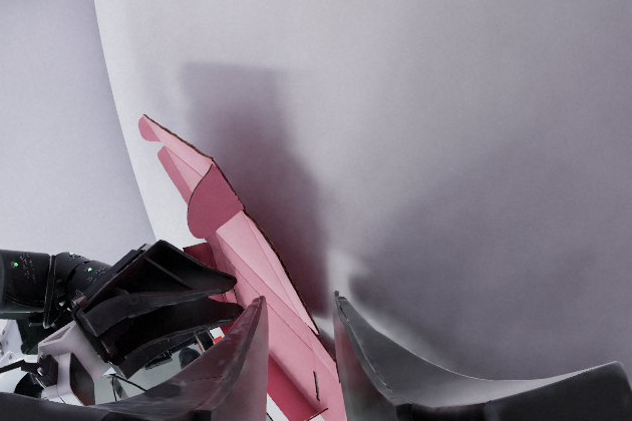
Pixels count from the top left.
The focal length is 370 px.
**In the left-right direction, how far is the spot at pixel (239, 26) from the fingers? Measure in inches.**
0.8 to the left

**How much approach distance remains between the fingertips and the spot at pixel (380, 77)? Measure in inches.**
0.4

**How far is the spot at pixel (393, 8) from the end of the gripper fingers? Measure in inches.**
3.8

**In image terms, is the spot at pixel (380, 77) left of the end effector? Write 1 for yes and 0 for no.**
0

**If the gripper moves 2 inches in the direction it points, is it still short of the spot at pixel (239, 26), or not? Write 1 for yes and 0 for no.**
1

